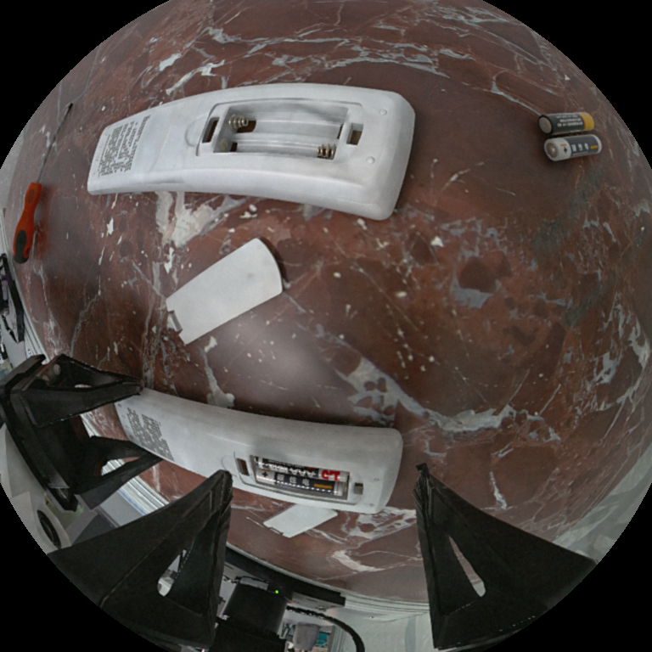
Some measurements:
The depth of the point at [106, 210] minus the depth of the battery located at [548, 151] comes out to 4.5 cm.
From the viewpoint of this photo, the white remote control located at [189, 440] is 10.9 cm away.
Of the point at [337, 274] and the point at [389, 583], the more distant from the viewpoint is the point at [389, 583].
The point at [188, 293] lies at roughly 10.2 cm from the camera.
The distance separating the white remote control located at [189, 440] and the battery located at [548, 151] is roughly 22.7 cm.
From the lens, the point at [163, 463] is about 15.2 cm away.
From where the picture was taken, the point at [437, 396] is about 9.9 cm away.
The photo places the point at [385, 388] at a depth of 10.2 cm.
